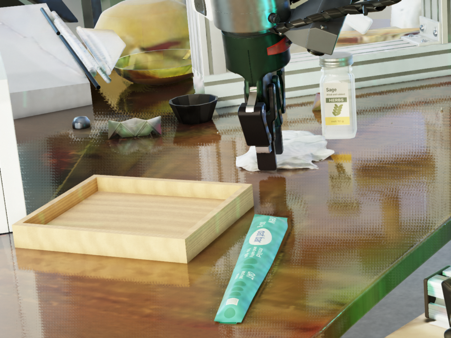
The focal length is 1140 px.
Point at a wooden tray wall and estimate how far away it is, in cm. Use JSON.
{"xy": [236, 199], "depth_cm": 120.7}
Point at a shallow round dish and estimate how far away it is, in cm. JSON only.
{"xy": [164, 64], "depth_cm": 194.7}
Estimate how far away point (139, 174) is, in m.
1.395
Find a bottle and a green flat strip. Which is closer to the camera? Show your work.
Bottle: pixel (344, 105), depth ~ 145.5 cm
Green flat strip: pixel (244, 280), depth ~ 102.7 cm
Depths: 102.7 < 145.5
Closer: green flat strip
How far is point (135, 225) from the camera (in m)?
1.196
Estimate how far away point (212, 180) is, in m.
1.351
